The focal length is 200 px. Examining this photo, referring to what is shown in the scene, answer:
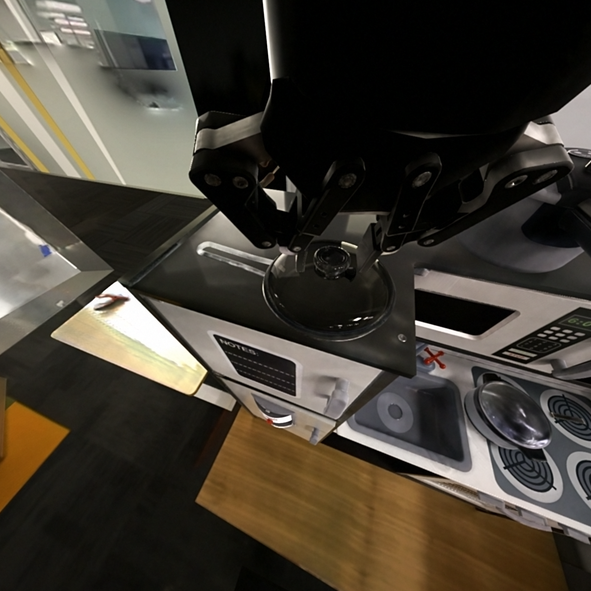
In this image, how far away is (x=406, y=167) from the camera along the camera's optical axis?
2.72 inches

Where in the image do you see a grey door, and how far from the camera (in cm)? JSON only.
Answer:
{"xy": [276, 414], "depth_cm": 44.9}

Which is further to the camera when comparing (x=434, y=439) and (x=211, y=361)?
(x=434, y=439)

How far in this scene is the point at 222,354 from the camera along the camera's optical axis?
0.316 metres

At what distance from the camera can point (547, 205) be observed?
183 mm

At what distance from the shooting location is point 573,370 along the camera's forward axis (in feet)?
0.883

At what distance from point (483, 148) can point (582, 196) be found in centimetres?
20.3

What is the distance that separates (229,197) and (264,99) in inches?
1.30

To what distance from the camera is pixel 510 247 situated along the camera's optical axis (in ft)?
0.720

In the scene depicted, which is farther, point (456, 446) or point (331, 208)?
point (456, 446)

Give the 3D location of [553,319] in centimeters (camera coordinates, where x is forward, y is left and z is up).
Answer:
(25.2, -31.7, -3.1)

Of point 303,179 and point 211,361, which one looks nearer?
point 303,179

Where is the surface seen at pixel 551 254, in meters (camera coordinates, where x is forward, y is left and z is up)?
(0.208, -0.259, 0.041)

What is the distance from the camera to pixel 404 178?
70 millimetres

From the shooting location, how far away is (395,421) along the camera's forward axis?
51.4cm

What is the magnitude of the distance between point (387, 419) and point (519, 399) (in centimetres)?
28.5

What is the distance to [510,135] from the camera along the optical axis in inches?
2.46

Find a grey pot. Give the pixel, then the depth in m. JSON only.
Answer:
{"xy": [525, 427], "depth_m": 0.443}

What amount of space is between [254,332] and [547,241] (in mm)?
300
